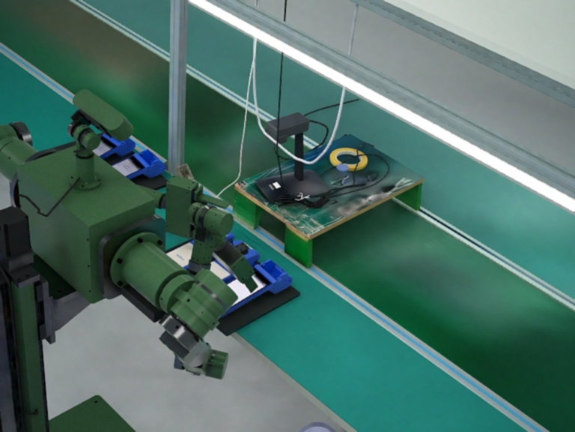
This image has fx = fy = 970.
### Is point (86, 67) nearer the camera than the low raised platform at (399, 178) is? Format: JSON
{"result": false}

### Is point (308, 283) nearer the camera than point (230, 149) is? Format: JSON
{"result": true}

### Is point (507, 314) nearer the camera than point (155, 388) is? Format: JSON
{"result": true}

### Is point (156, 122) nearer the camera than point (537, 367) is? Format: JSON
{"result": false}

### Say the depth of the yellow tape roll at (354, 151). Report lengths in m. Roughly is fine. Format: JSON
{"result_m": 2.9}

